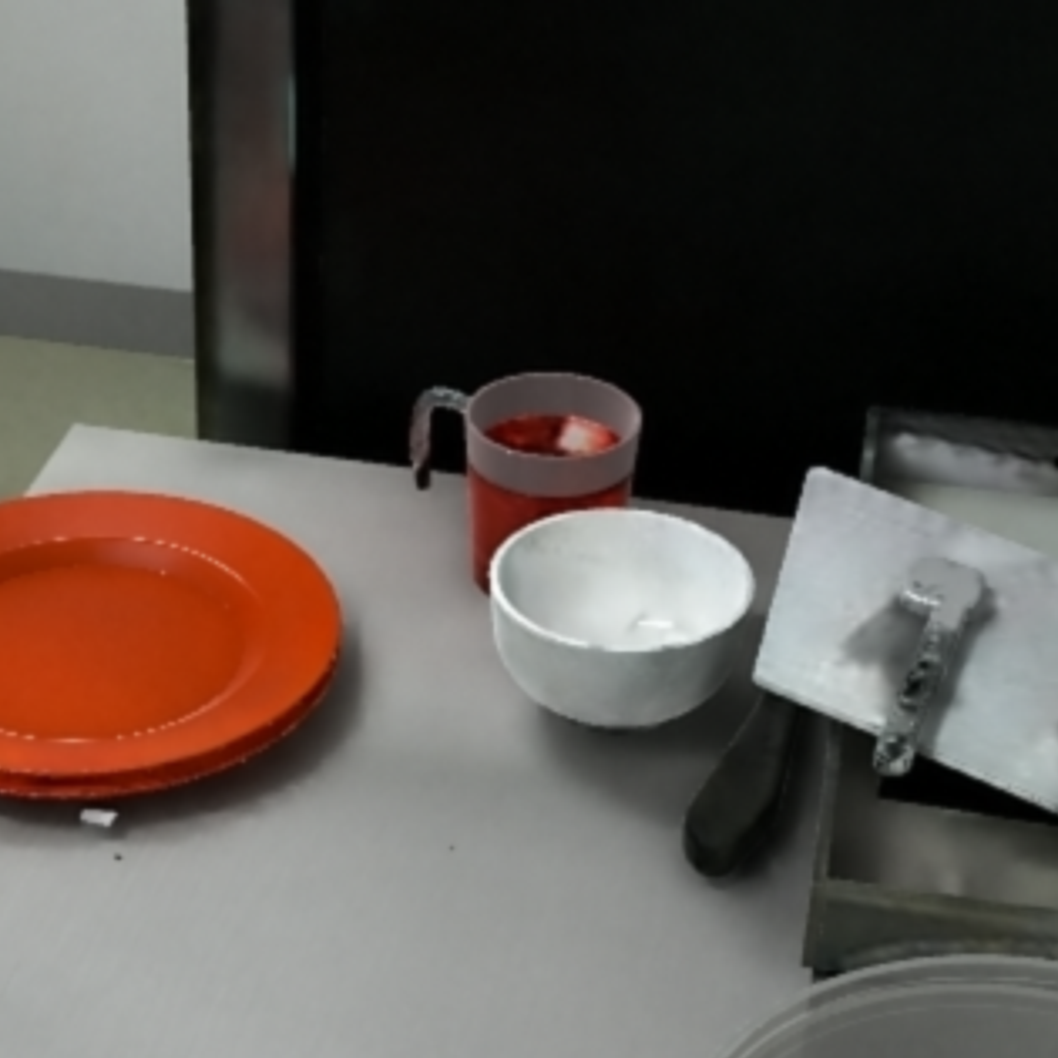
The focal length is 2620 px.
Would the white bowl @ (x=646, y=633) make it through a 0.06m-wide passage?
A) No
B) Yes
A) No
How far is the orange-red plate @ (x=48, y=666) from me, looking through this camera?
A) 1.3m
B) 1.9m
A) 1.3m
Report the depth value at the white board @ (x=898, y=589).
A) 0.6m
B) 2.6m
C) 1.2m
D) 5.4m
C) 1.2m
